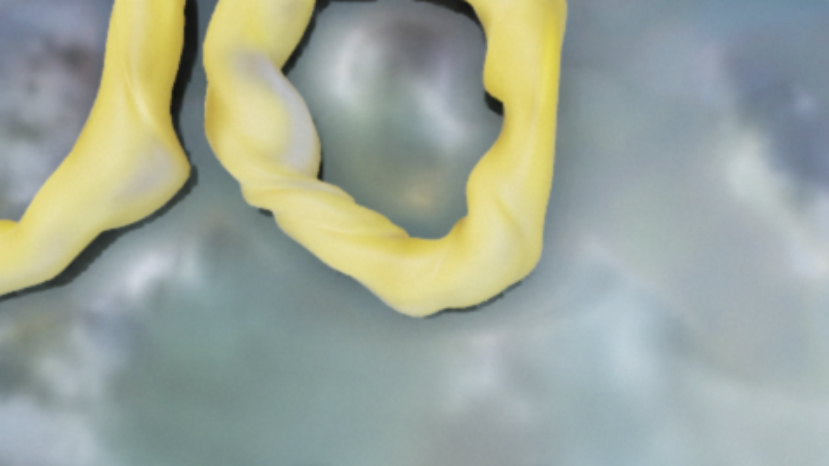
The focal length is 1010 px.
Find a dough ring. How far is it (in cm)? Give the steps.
Location: (283, 134)
Opposite edges: (206, 96), (556, 127)
Apparent size = sqrt((556 - 206)^2 + (127 - 96)^2) = 351 px
Actual size: about 4.8 cm
Depth = focal length * actual size / apparent size = 1010 * 4.8 / 351 = 13.8 cm
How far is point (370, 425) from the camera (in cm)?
14.2
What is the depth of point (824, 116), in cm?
14.6
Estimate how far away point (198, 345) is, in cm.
14.3
